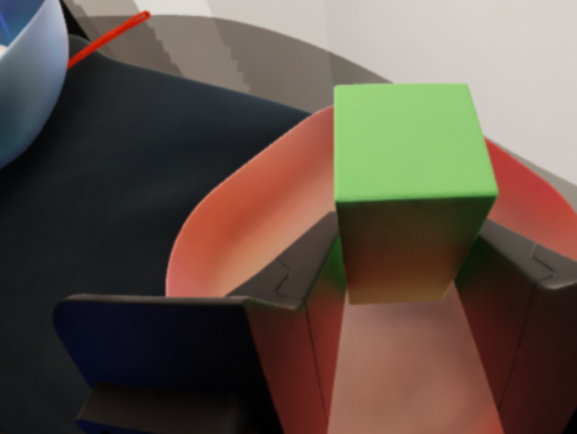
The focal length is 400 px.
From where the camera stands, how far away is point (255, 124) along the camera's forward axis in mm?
194

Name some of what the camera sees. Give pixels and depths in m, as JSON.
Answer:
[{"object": "blue bowl", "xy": [12, 90], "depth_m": 0.165}, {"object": "green block", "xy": [403, 191], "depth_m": 0.064}]

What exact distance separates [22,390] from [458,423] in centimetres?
18.2

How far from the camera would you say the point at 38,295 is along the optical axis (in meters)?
0.168

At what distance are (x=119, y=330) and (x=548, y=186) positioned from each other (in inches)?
5.67

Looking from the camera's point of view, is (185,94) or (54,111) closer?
(185,94)

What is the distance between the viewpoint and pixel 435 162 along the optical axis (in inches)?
2.60

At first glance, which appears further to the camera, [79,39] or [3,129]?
[79,39]

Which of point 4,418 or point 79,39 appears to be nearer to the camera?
point 4,418

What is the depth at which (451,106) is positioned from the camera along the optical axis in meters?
0.072

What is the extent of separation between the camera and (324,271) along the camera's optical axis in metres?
0.077

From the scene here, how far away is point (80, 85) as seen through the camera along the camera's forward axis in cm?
24.6

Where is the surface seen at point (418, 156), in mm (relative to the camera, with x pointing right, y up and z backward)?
(23, 11, -67)

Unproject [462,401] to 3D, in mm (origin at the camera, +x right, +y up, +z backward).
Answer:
(56, -62, -114)

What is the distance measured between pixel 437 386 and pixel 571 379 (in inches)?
3.17

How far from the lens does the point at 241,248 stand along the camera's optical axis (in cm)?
15.8

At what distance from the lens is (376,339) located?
0.429 feet

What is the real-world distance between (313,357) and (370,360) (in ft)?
0.224
